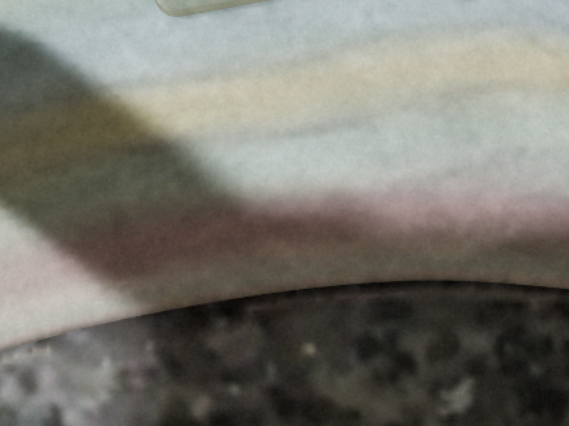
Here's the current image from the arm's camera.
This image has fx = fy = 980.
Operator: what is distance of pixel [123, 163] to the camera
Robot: 13.3cm
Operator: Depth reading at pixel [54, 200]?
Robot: 13.3cm
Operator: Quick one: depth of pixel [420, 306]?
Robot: 14.2cm
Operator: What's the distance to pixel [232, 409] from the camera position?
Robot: 14.0cm
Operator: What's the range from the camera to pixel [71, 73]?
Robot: 13.4cm
